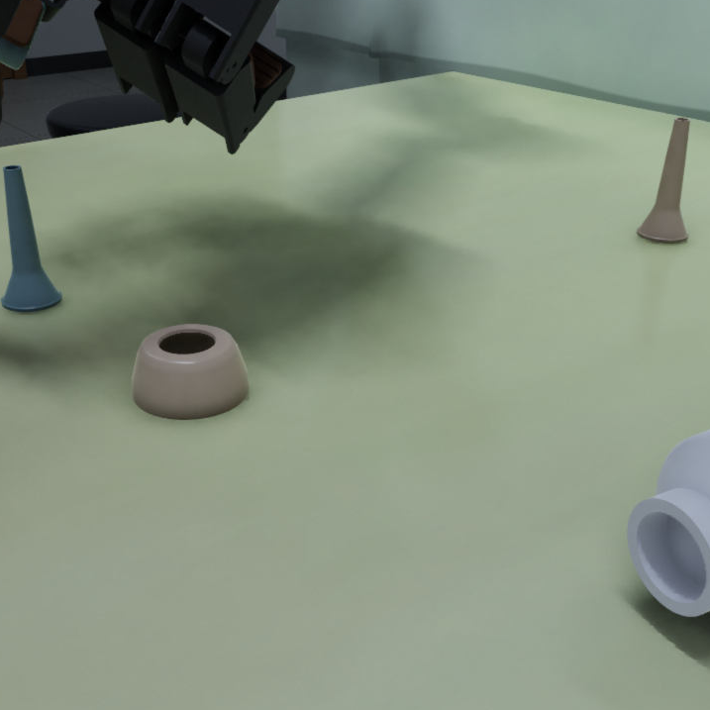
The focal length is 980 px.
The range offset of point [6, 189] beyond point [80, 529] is 0.109 m.
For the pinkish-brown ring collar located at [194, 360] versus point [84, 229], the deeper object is point [84, 229].
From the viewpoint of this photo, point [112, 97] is 2.036 m away.
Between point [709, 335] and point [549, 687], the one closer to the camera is point [549, 687].
